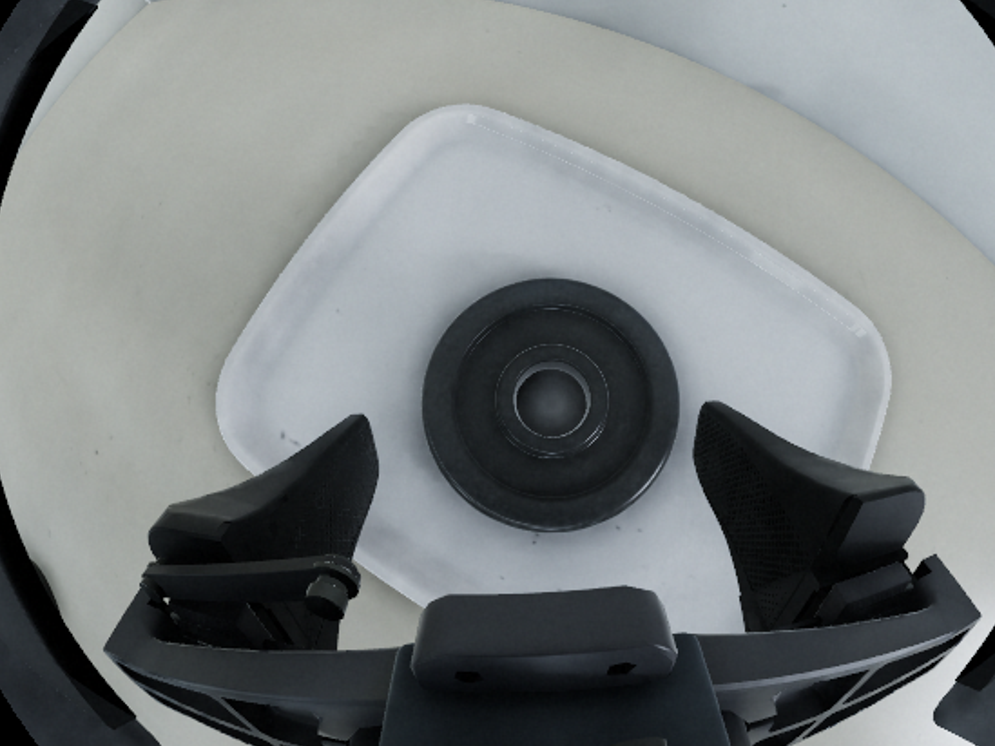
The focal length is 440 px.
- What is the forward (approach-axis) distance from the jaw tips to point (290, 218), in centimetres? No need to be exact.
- 10 centimetres
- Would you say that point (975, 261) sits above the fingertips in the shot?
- yes
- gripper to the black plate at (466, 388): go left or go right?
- left
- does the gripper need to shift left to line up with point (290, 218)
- yes
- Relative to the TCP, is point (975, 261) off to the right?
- yes
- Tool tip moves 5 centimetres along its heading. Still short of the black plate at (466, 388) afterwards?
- no
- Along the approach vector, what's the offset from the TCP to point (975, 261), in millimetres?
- 89 millimetres
